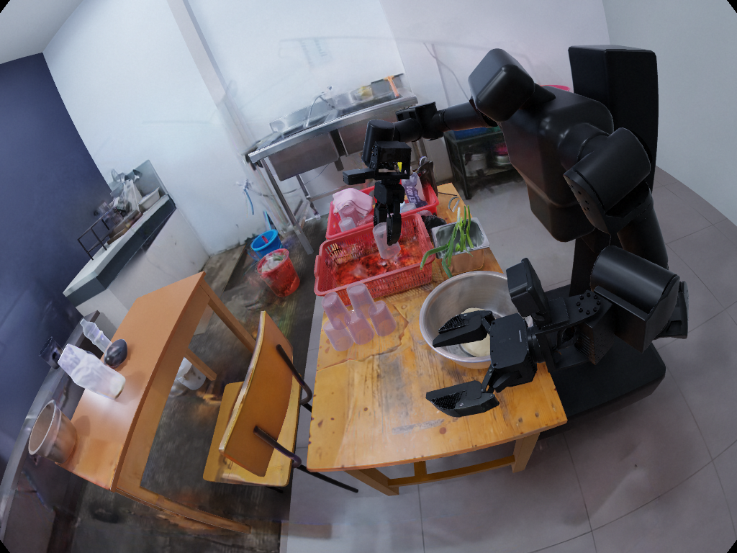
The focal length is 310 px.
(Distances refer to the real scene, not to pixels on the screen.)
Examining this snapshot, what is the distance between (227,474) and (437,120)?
1349mm

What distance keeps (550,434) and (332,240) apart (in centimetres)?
107.5

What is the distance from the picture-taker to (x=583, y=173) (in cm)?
35.4

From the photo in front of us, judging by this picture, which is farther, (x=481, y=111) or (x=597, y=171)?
(x=481, y=111)

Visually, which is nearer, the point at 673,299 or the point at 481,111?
the point at 673,299

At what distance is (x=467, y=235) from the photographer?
3.181 feet

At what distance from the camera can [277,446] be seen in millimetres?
677

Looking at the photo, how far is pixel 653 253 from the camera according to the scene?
37.2 cm

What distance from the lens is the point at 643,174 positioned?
1.031ft

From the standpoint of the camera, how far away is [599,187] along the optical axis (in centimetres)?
34.1

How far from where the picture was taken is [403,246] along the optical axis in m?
1.160

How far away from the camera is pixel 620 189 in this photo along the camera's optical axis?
1.088 ft

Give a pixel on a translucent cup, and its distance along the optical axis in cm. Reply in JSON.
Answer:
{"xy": [382, 246], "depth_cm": 86.9}

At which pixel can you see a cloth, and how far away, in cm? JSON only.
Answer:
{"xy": [362, 199], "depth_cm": 132.2}

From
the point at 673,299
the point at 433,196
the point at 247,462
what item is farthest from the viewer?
the point at 433,196

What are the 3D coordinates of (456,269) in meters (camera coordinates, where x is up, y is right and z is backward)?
(0.021, 0.272, -0.936)

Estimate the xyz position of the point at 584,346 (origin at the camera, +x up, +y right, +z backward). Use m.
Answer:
(-0.089, 0.273, -0.324)

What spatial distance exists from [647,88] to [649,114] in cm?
6.1

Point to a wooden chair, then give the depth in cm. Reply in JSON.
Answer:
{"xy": [273, 376], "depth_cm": 71.1}

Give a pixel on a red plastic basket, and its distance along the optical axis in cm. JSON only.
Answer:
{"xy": [379, 273], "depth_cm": 108.9}

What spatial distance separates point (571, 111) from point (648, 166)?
17.2 cm
